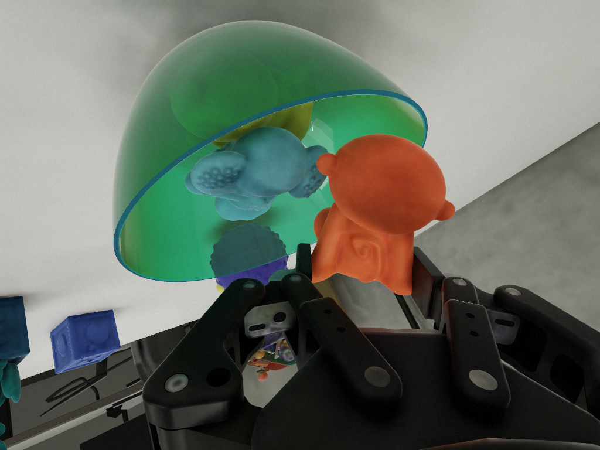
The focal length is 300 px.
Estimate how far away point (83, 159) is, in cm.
17.3
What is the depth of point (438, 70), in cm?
24.2
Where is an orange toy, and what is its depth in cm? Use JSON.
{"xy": [357, 229], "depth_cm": 14.6}
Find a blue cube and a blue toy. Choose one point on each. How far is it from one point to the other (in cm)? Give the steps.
Blue cube: at (92, 330), depth ≈ 38.1 cm
Blue toy: at (239, 174), depth ≈ 13.8 cm
Gap across the image ≈ 28.1 cm
Depth gap = 38.1 - 13.8 = 24.3 cm
Total distance = sqrt(gap across the image^2 + depth gap^2) = sqrt(28.1^2 + 24.3^2) = 37.1 cm
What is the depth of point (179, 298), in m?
0.507
